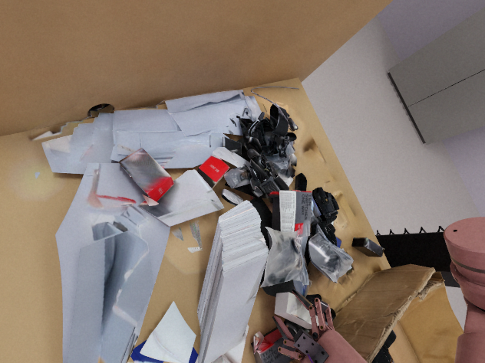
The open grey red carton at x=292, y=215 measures 8.0 cm across.
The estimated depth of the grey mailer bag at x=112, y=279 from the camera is 40.8 cm.
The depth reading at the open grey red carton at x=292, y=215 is 46.5 cm.
